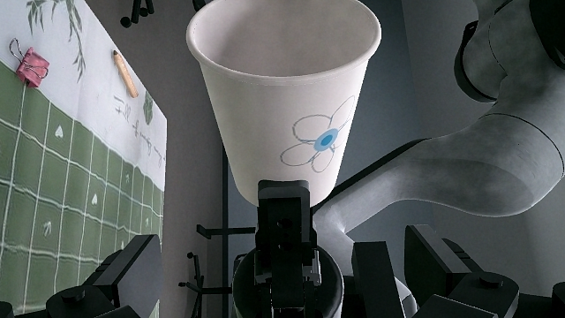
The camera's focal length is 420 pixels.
> Please report the distance between the lens and the wooden pencil at (130,81).
62.8cm
> Give me the depth of point (8,142).
35.7cm
> How much distance lies between the wooden pencil at (130,81) and the pink binder clip at (36,64), point to point?
23.8cm
> Where along the depth axis is the pink binder clip at (36,64), counting from the camera?
39.2cm
> distance camera point (229,24)
18.5cm
> Is point (350,80) in excess of 10cm from the lens? Return a boolean.
True
> Would you say point (18,193) or point (96,29) is farther from the camera?
Point (96,29)
